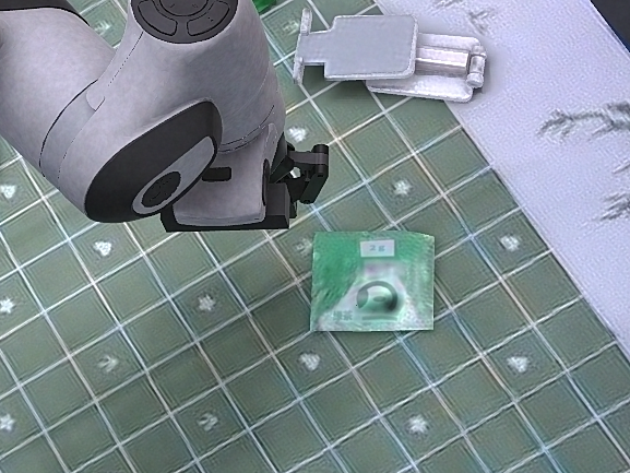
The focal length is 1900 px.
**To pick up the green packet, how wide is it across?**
The green packet: about 0.10 m.

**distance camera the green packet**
Roughly 1.59 m.

